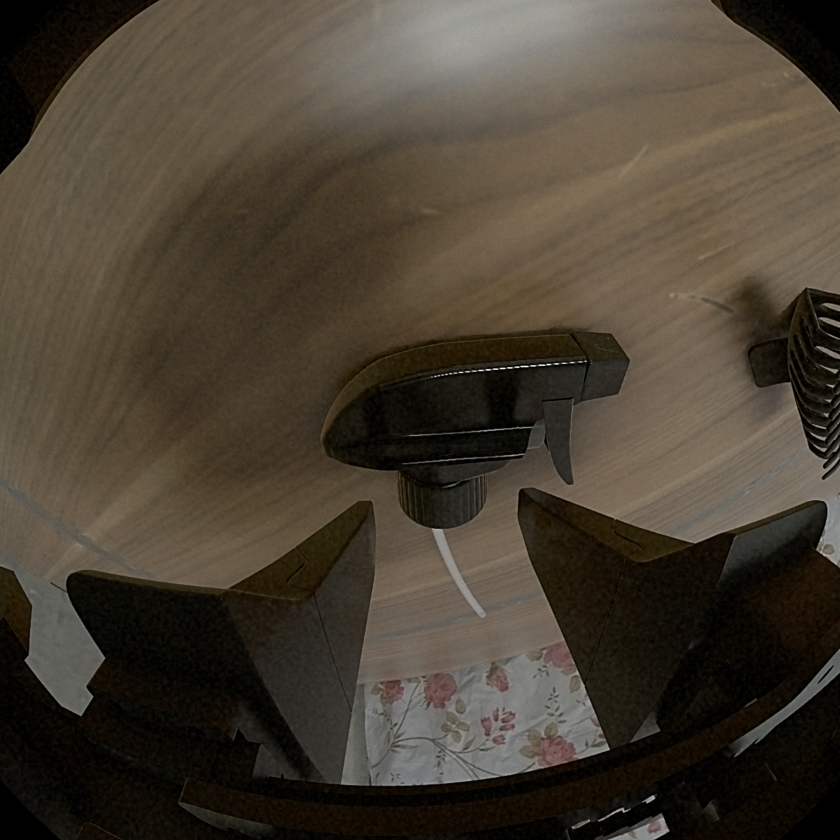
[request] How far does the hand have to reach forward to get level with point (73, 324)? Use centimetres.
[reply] 0.5 cm
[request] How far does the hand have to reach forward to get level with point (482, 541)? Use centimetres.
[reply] 7.8 cm
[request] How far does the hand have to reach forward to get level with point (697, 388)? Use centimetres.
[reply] 3.3 cm
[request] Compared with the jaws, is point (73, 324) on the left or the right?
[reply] Left
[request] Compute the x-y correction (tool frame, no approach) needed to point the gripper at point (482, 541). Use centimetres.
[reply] 3.0 cm right, 6.4 cm down
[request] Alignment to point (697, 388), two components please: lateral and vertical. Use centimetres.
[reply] 11.5 cm right, 3.2 cm up
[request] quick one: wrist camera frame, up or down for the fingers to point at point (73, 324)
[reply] Up
